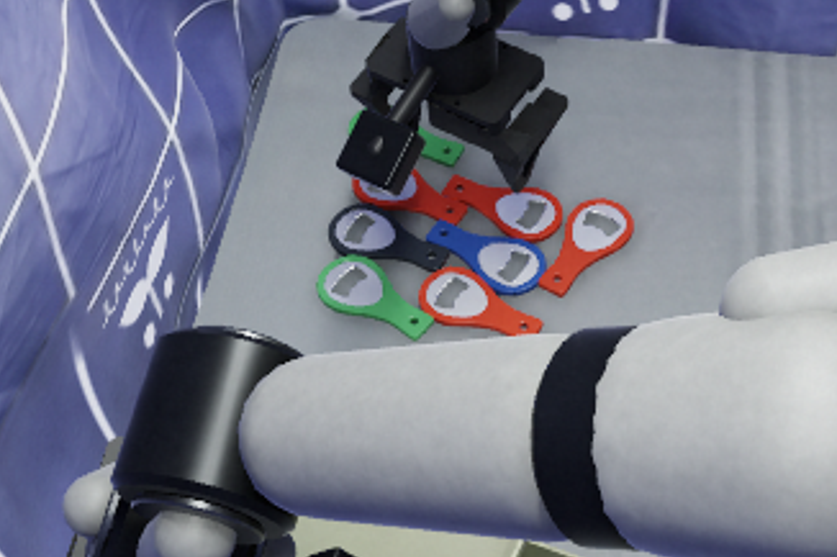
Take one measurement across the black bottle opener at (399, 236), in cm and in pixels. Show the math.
Actual span ≈ 8.5 cm
Edges: (329, 224), (438, 244)
Span in the image = √((438 - 329)² + (244 - 224)²) = 111 px
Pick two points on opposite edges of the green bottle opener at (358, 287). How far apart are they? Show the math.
Actual span ≈ 8.7 cm
Edges: (321, 274), (428, 313)
Span in the image = √((428 - 321)² + (313 - 274)²) = 114 px
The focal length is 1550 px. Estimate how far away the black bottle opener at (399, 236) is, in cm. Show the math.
Depth = focal length · actual span / span in the image = 1550 · 8.5 / 111 = 118.7 cm
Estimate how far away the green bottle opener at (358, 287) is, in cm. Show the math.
Depth = focal length · actual span / span in the image = 1550 · 8.7 / 114 = 118.3 cm
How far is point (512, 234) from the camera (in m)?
1.15
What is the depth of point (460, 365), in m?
0.45
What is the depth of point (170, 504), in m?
0.50
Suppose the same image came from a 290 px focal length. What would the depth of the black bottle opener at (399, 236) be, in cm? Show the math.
Depth = focal length · actual span / span in the image = 290 · 8.5 / 111 = 22.2 cm
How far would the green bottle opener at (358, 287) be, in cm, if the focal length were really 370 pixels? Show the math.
Depth = focal length · actual span / span in the image = 370 · 8.7 / 114 = 28.2 cm
